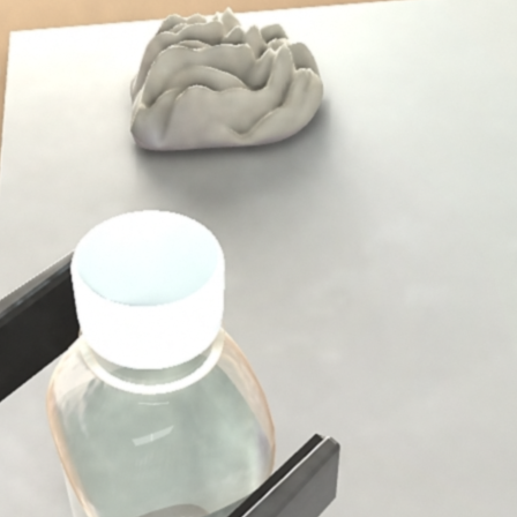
More than 0.068 m wide: is that true of the crumpled rag? Answer in JSON.

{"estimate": true}

Guess how far the crumpled rag is from the lens. In m, please. Round it. Answer in JSON.

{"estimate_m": 0.54}

